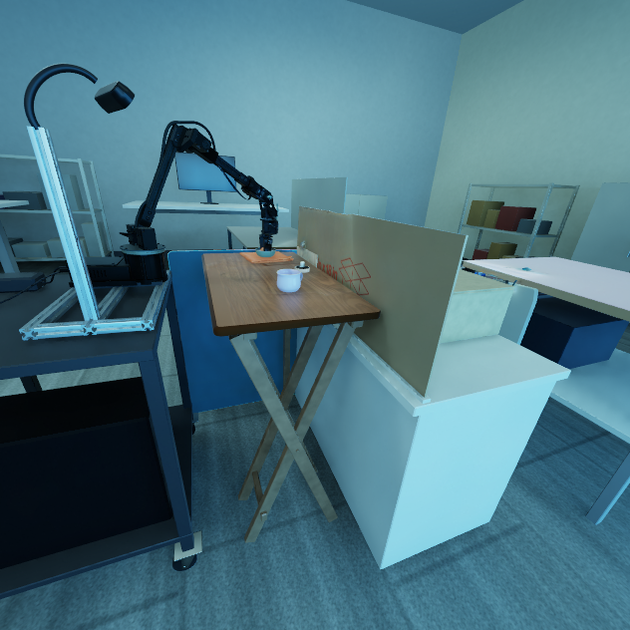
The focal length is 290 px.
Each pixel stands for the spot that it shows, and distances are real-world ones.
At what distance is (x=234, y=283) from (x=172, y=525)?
622mm

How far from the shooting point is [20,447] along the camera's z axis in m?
0.526

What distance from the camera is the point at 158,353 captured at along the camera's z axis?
172.9cm

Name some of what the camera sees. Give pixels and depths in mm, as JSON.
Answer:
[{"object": "upright thin panel", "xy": [406, 326], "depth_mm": 550}]

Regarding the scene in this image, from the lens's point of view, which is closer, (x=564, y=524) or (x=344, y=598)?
(x=344, y=598)

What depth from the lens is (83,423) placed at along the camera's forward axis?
1.877ft

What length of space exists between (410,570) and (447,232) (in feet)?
2.887

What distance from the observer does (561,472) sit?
109.9cm

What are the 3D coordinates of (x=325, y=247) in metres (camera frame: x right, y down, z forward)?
(0.030, -0.200, 0.867)

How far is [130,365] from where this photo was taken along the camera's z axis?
5.245ft

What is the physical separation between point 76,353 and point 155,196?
1.379ft

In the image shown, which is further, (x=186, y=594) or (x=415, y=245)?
(x=186, y=594)

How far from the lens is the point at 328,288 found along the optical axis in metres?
0.738

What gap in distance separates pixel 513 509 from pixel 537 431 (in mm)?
497

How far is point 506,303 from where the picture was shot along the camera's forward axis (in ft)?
2.506

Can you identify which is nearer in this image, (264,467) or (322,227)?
(322,227)

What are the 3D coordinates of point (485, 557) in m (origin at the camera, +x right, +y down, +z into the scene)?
(0.484, 0.684, 0.817)

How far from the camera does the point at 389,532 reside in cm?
67.3
